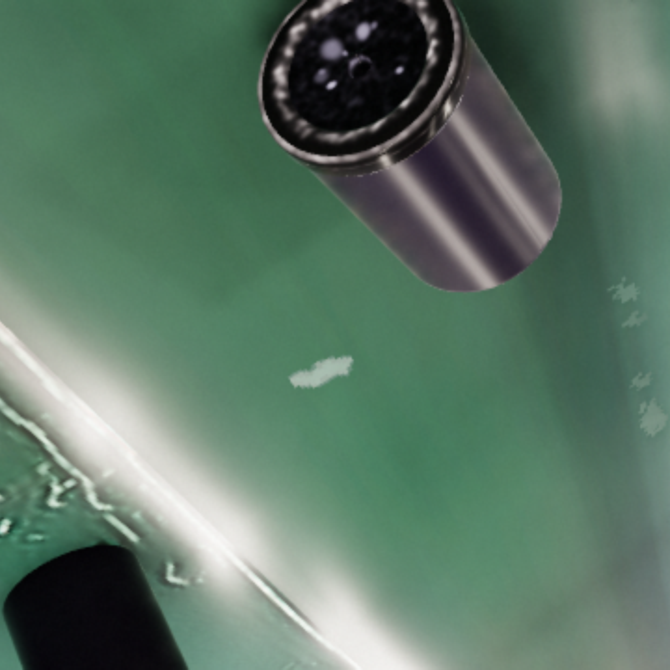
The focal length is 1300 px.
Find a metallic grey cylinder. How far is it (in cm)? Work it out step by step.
Position in the image: (449, 168)
Edge pixels: (345, 206), (485, 59)
Apparent size = √((485 − 345)² + (206 − 59)²) = 203 px
Actual size ≈ 5.9 cm
Distance from the camera = focal length × actual size / apparent size = 1300 × 5.9 / 203 = 37.8 cm
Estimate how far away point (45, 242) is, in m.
0.40
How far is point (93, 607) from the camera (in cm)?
52.4
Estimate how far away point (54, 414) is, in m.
0.47
